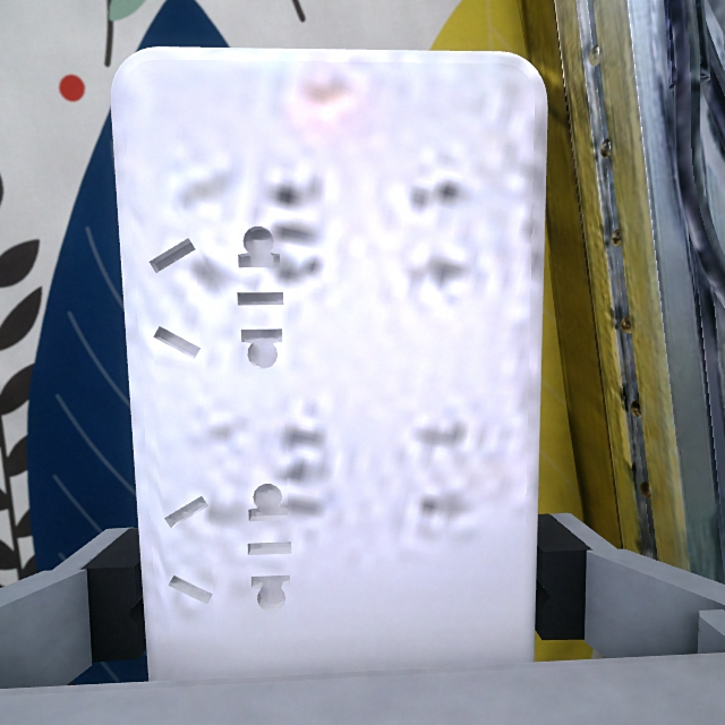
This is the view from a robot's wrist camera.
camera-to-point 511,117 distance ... 5.9 cm
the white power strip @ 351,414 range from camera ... 6.2 cm
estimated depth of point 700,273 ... 14.7 cm
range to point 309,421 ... 6.2 cm
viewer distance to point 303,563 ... 6.4 cm
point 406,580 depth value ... 6.5 cm
